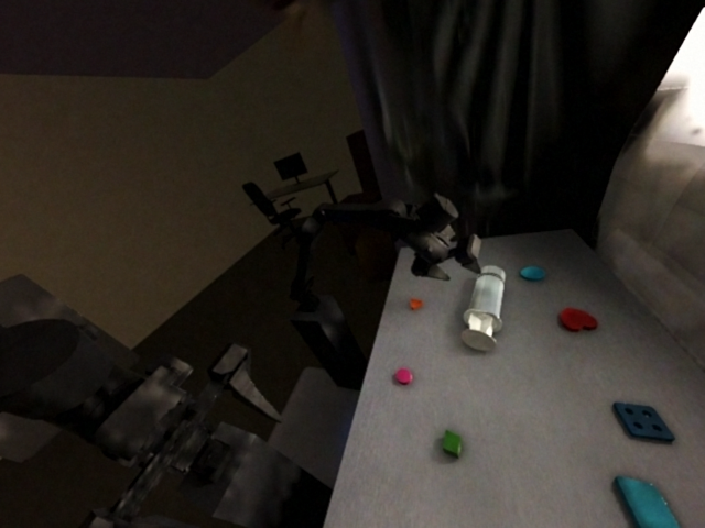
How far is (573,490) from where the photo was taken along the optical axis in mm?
324

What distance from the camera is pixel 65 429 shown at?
0.19m

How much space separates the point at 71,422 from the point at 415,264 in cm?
60.1

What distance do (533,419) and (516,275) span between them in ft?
1.35

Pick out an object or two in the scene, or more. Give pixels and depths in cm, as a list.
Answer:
- teal block (646, 494): 29.4 cm
- red heart-shaped block (586, 322): 48.9 cm
- syringe (479, 316): 54.4 cm
- blue block (649, 432): 33.7 cm
- green cube (454, 440): 39.3 cm

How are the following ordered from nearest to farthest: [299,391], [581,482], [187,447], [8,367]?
[8,367]
[581,482]
[187,447]
[299,391]

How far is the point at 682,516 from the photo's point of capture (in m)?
0.28

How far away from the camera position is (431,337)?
0.60 metres

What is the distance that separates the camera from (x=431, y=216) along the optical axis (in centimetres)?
45.2

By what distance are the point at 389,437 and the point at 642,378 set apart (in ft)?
1.57

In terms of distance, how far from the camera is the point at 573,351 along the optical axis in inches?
18.34

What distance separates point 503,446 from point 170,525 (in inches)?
18.81

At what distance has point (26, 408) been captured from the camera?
15.4cm

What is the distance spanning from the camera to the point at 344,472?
42.9 centimetres

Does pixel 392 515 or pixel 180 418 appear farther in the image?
pixel 392 515

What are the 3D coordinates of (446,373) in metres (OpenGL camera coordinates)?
(0.222, -0.258, -0.514)

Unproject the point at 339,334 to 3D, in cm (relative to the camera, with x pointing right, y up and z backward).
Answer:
(-5.5, -30.6, -94.0)

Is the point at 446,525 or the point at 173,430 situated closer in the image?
the point at 173,430
